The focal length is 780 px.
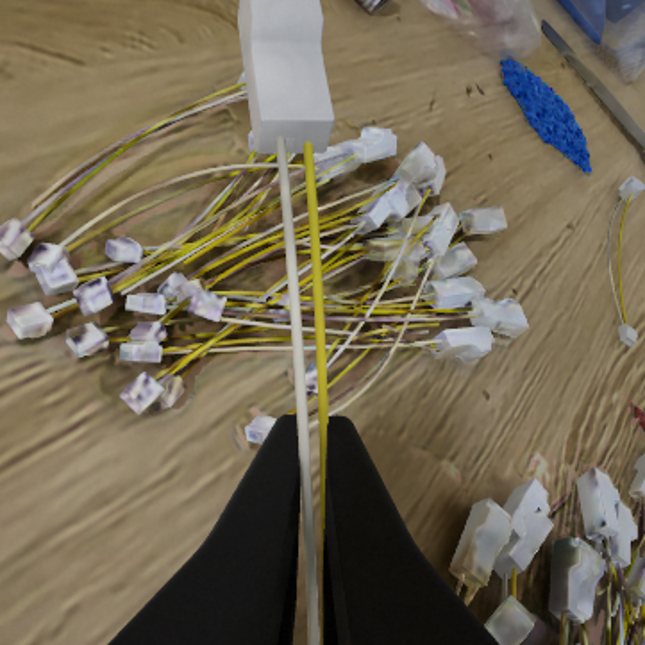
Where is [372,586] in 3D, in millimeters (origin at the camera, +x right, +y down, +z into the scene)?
(4, 23, 69)

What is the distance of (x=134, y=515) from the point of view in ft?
0.626

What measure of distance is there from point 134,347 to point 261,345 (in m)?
0.049

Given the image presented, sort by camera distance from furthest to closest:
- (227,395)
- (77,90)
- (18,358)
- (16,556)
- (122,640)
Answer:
(77,90) > (227,395) > (18,358) > (16,556) > (122,640)

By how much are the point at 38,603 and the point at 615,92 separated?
1.727 ft

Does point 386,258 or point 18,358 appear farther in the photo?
point 386,258

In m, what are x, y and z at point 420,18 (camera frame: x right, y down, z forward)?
(0.055, -0.170, 0.433)

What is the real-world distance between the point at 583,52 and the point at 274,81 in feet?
1.729

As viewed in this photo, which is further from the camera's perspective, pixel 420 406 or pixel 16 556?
pixel 420 406

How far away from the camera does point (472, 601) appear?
0.777 ft

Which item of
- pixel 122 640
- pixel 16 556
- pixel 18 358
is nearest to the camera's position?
pixel 122 640

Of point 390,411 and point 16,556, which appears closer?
point 16,556

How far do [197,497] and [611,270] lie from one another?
282 millimetres

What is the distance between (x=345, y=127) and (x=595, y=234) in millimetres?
165

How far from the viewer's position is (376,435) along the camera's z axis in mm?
250

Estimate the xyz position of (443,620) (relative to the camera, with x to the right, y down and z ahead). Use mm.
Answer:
(10, 24, 65)

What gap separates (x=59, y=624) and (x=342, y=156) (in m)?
0.185

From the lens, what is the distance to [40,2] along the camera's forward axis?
26.5cm

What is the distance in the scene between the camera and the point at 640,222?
0.460 meters

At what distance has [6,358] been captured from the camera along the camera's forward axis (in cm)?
19.3

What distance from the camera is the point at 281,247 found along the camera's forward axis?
255 mm

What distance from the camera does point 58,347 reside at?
0.202 metres

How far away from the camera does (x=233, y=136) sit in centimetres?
28.6
